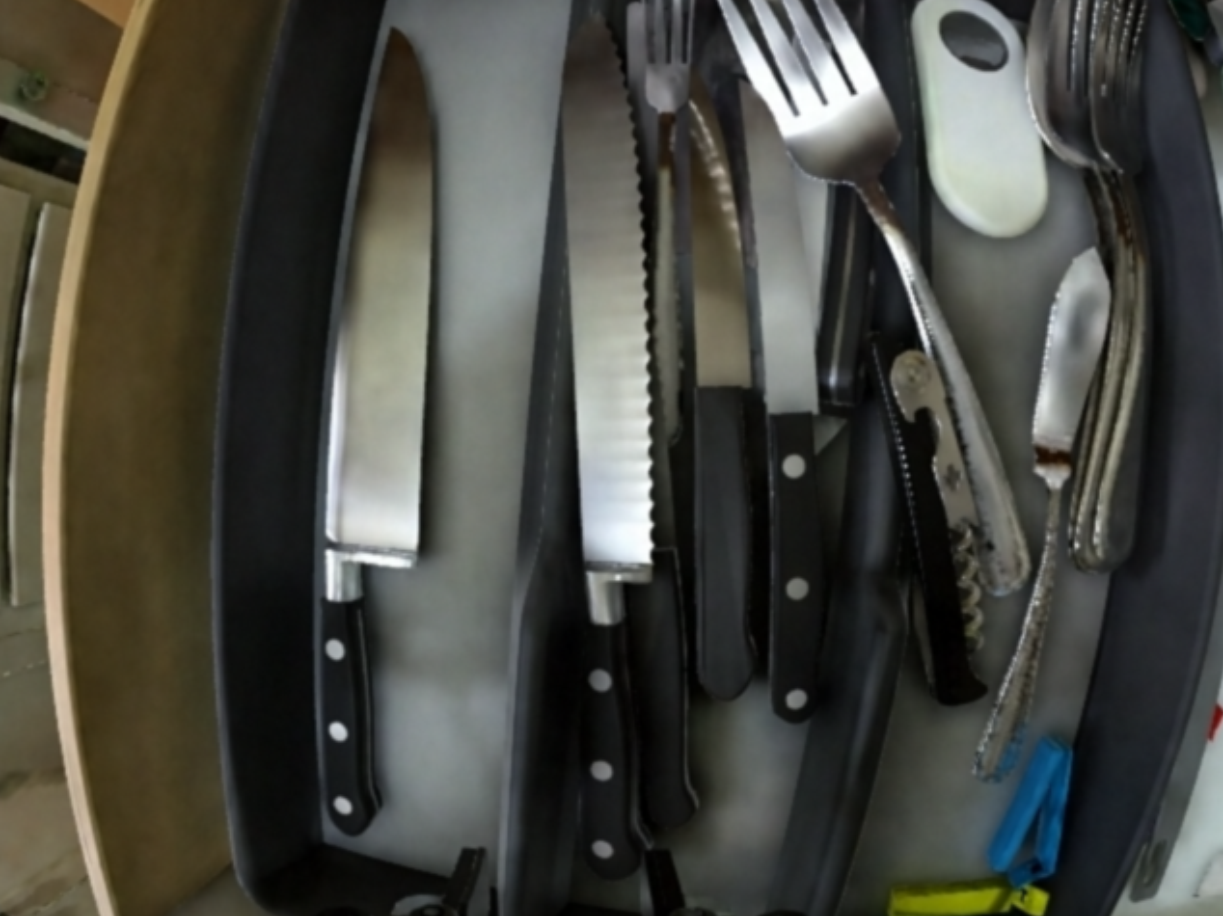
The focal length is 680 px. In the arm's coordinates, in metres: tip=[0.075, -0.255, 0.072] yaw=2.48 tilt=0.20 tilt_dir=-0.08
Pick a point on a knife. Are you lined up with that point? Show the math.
Knife: at (716, 645)
Where the gripper would land: (588, 805)
Error right in the picture: about 0.042 m
Error up in the picture: about 0.060 m
Picture right, in the arm's axes = (cos(yaw), sin(yaw)) = (cos(2.48), sin(2.48)) = (-0.789, 0.614)
Picture up, in the arm's axes = (-sin(yaw), cos(yaw)) = (-0.614, -0.789)
Move = error right * picture right + error up * picture up = 0.042 * (-0.789, 0.614) + 0.060 * (-0.614, -0.789) = (-0.070, -0.022) m
New position = tip + move = (0.075, -0.255) + (-0.070, -0.022) = (0.005, -0.277) m
Distance to move = sqrt((-0.070)^2 + (-0.022)^2) = 0.073 m
Lined up (within 0.02 m)? 0.073 >= 0.02, so no
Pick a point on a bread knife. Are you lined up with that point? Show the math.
Bread knife: at (589, 72)
Where the gripper would land: (588, 805)
Error right in the picture: about 0.001 m
Error up in the picture: about 0.252 m
Picture right, in the arm's axes = (cos(yaw), sin(yaw)) = (cos(2.48), sin(2.48)) = (-0.789, 0.614)
Picture up, in the arm's axes = (-sin(yaw), cos(yaw)) = (-0.614, -0.789)
Move = error right * picture right + error up * picture up = 0.001 * (-0.789, 0.614) + 0.252 * (-0.614, -0.789) = (-0.156, -0.198) m
New position = tip + move = (0.075, -0.255) + (-0.156, -0.198) = (-0.081, -0.453) m
Distance to move = sqrt((-0.156)^2 + (-0.198)^2) = 0.252 m
Lined up (within 0.02 m)? 0.252 >= 0.02, so no
